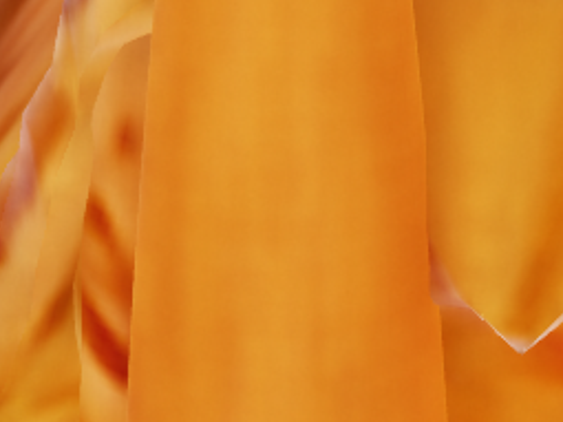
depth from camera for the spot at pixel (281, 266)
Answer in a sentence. The spot at pixel (281, 266) lies at roughly 6.7 in from the camera.
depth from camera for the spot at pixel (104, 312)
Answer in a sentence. The spot at pixel (104, 312) lies at roughly 8.6 in from the camera.
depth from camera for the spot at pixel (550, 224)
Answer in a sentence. The spot at pixel (550, 224) lies at roughly 6.5 in from the camera.
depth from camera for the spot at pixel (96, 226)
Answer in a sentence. The spot at pixel (96, 226) lies at roughly 8.4 in from the camera.
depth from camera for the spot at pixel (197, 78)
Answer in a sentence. The spot at pixel (197, 78) lies at roughly 6.7 in from the camera.
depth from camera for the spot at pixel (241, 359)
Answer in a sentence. The spot at pixel (241, 359) lies at roughly 6.9 in from the camera.
